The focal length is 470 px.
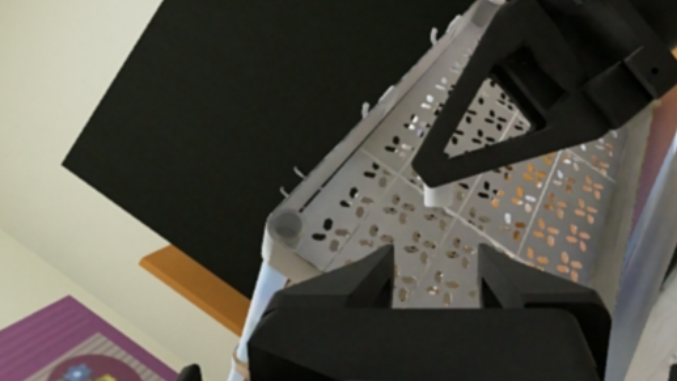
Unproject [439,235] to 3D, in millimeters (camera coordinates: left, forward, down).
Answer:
(-67, 302, 28)

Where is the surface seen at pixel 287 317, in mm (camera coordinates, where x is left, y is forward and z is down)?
(9, 111, 26)

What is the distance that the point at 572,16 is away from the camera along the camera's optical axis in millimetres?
179

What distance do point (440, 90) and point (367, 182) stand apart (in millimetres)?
113

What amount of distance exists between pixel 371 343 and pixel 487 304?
77 millimetres

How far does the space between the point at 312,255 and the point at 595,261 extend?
7.87 inches

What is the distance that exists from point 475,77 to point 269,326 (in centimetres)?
12.8

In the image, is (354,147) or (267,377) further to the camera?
(354,147)

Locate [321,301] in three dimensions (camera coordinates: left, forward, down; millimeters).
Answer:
(2, 113, 24)

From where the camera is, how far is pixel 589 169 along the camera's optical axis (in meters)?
0.362

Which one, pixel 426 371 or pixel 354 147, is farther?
pixel 354 147

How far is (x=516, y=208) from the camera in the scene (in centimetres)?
32.6

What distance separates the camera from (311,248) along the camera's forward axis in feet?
0.923

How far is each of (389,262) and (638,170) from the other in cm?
27.1

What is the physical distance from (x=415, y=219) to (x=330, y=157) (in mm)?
71

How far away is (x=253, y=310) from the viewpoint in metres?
0.355

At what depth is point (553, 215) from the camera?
0.330 meters

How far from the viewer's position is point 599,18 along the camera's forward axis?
16.1 centimetres

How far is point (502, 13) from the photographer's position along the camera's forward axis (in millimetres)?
173

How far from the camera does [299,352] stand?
0.104 m
